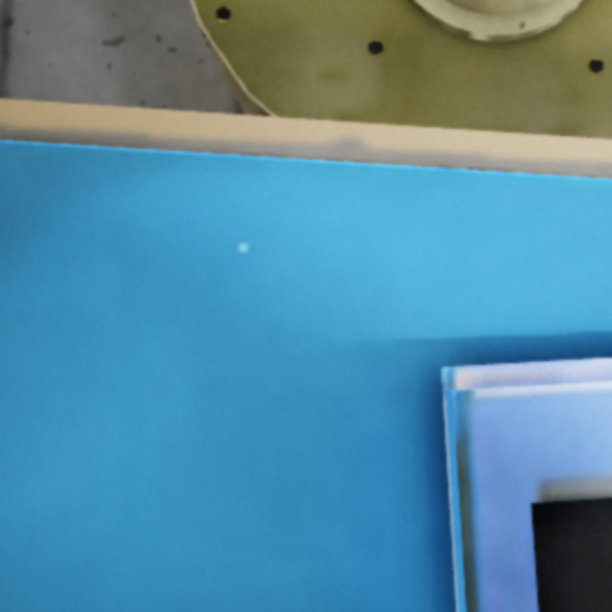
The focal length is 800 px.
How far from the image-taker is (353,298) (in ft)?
0.483

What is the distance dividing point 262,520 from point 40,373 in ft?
0.156

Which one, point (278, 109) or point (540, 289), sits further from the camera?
point (278, 109)

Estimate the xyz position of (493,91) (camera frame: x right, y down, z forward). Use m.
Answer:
(0.157, -0.180, 0.664)

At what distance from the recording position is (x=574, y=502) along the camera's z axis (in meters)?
0.132

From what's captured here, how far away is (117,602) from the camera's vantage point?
145 millimetres

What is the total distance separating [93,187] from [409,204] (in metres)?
0.058

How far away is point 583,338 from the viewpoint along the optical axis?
142mm

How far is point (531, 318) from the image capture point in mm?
144

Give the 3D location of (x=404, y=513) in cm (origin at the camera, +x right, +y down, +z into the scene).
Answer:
(1.8, 3.7, 14.2)

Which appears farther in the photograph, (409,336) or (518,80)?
(518,80)

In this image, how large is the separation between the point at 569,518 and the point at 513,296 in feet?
0.133

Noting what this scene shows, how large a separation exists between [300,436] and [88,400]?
0.038 metres

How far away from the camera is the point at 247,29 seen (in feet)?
2.260

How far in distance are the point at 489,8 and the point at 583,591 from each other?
0.604 meters

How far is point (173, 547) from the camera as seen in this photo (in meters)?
0.145

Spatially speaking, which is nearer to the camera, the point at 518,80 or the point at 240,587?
the point at 240,587

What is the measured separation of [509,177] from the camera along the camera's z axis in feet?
0.482

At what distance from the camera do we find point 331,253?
14.8 centimetres

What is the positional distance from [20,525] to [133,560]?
0.068 ft

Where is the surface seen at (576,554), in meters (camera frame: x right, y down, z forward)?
(0.046, 0.042, 0.131)
